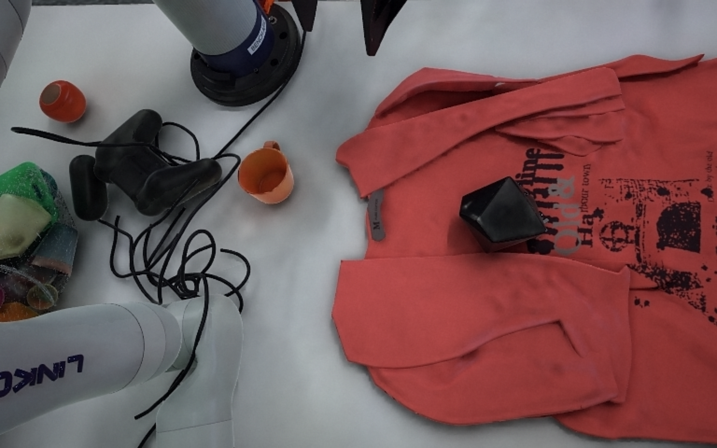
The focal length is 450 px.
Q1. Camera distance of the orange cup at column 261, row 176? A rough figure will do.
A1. Approx. 54 centimetres

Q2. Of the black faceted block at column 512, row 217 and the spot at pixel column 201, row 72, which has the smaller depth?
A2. The black faceted block at column 512, row 217

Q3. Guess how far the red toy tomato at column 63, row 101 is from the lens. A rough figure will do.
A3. Approx. 62 centimetres

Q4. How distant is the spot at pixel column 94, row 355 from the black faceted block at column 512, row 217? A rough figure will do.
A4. Approx. 35 centimetres

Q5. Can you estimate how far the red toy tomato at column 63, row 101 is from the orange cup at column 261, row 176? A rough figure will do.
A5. Approx. 32 centimetres

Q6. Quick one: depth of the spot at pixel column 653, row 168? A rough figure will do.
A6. Approx. 44 centimetres

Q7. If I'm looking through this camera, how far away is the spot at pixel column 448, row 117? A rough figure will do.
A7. Approx. 48 centimetres

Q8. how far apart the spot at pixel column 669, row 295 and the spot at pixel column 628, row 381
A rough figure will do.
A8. Approx. 9 centimetres

